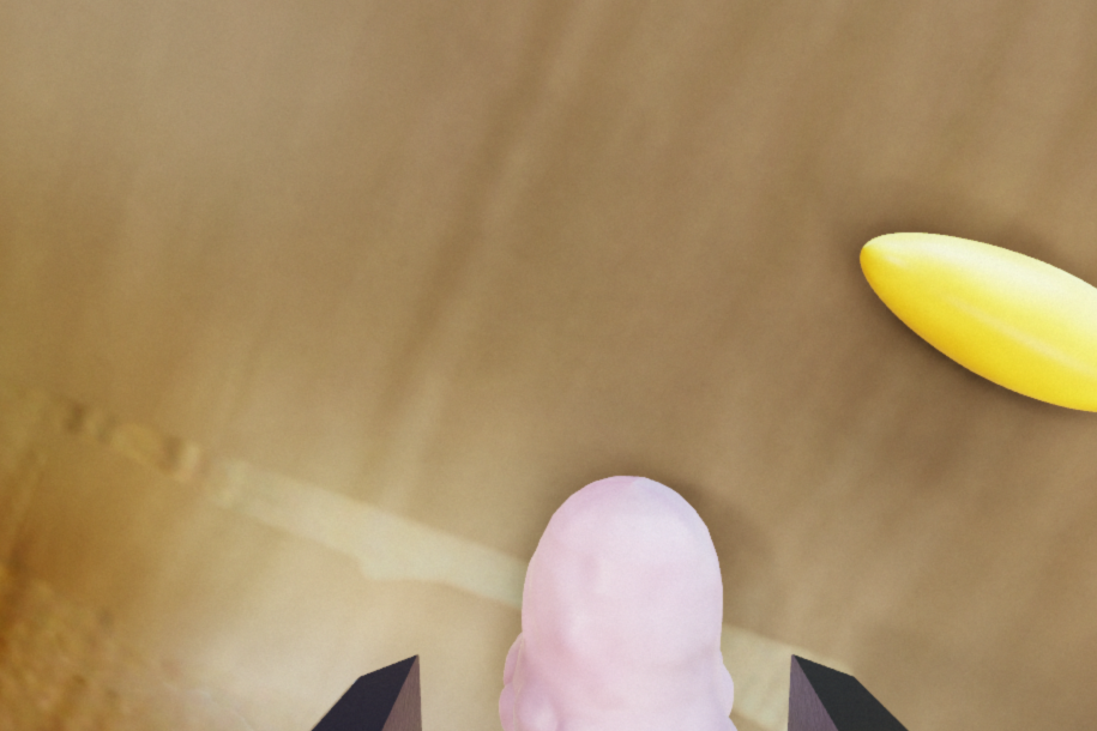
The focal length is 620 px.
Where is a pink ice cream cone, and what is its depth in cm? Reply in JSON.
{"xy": [613, 665], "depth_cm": 9.5}
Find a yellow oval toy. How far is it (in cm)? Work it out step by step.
Position in the image: (978, 314)
Opposite edges: (987, 378), (1039, 261)
Size in the image = sqrt((1039 - 987)^2 + (378 - 261)^2) = 128 px
Real size: about 2.2 cm
Distance = focal length * real size / size in the image = 620 * 2.2 / 128 = 10.7 cm
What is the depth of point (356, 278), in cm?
12.5
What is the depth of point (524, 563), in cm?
13.2
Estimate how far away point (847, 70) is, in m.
0.119
